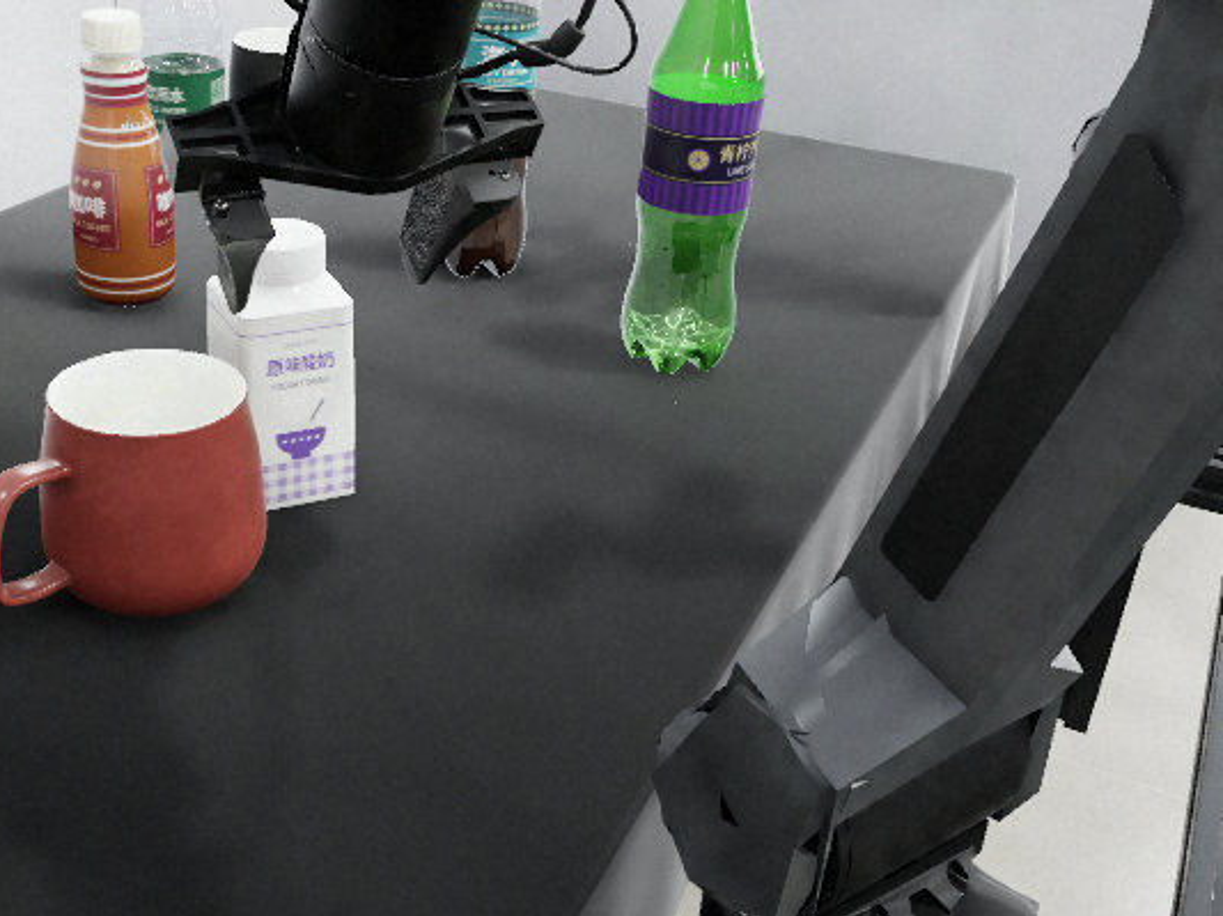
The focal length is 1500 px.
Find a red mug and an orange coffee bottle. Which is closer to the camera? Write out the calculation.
Red mug: at (147, 542), depth ≈ 58.2 cm
Orange coffee bottle: at (138, 237), depth ≈ 86.2 cm
Depths: 58.2 < 86.2
Closer: red mug
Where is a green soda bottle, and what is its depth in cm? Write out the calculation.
Pixel: (673, 249)
Endpoints: (638, 179), (749, 192)
Size in the image = sqrt((749 - 638)^2 + (192 - 179)^2) = 112 px
Real size ≈ 6.0 cm
Distance from the camera = focal length * real size / size in the image = 1500 * 6.0 / 112 = 80.4 cm
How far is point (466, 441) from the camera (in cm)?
76.4
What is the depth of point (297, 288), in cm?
65.7
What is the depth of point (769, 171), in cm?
119.6
